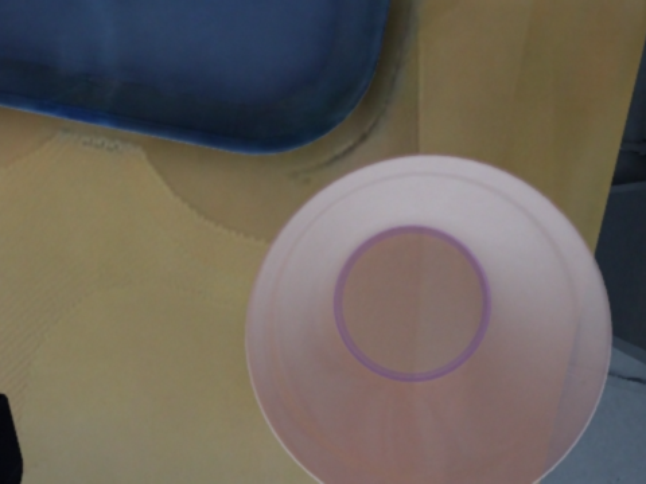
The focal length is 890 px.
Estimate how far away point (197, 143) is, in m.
0.237
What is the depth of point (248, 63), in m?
0.249
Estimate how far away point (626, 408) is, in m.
0.750
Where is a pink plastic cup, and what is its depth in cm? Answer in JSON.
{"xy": [499, 283], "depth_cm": 24.5}
